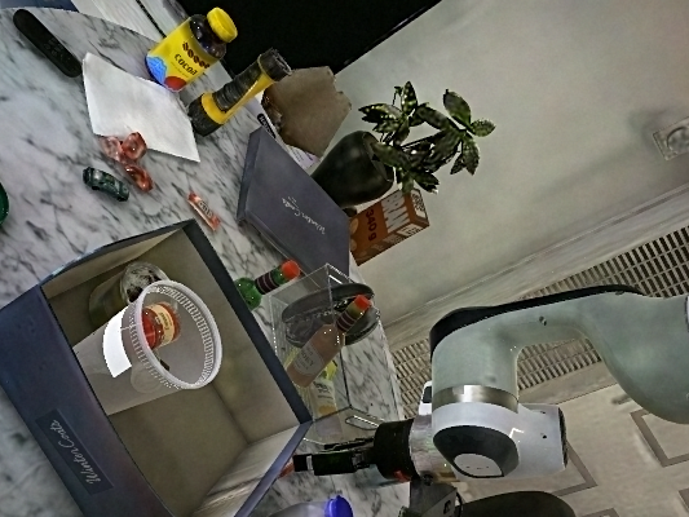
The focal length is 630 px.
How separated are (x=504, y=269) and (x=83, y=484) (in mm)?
1606

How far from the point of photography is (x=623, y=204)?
1863 millimetres

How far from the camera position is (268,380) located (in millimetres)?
837

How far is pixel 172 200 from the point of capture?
3.221 feet

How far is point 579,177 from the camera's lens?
1.84 m

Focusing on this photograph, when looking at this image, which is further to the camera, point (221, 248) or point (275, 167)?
point (275, 167)

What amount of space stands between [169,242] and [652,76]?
4.635 feet

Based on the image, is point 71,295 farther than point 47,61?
No

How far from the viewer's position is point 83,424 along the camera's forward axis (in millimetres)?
576

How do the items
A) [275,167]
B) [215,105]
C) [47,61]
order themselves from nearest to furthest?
[47,61], [215,105], [275,167]

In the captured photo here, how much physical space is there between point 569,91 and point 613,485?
1527mm

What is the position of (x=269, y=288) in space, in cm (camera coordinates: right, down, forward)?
(-10.1, 4.1, 84.9)

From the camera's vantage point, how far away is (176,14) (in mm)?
1566

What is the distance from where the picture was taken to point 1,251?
681 mm

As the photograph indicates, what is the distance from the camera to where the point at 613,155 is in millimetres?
1796

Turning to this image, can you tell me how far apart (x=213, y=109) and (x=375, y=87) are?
804 millimetres

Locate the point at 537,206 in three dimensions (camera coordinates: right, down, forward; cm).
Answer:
(57.4, -15.6, 190.6)

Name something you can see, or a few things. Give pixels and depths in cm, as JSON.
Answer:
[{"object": "white paper napkin", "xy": [115, 113], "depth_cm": 95.0}, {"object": "orange printed carton", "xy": [413, 217], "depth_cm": 146.7}, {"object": "grey blue box lid", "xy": [323, 234], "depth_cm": 132.5}, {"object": "potted plant", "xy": [348, 186], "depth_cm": 153.4}, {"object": "yellow capped jar", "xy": [182, 61], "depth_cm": 105.6}]
